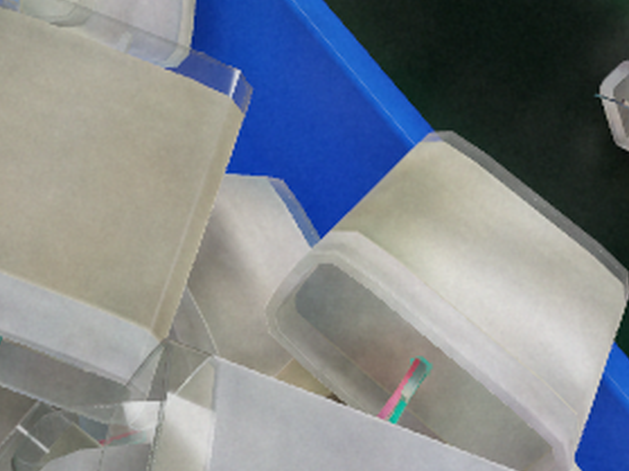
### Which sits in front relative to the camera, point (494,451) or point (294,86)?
Point (494,451).

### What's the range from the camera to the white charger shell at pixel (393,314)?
5.0 inches.

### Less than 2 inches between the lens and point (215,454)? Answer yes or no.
No.

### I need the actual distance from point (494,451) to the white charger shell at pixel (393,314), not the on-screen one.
0.9 inches.

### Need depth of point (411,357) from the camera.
5.1 inches.

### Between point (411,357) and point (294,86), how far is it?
3.8 inches.

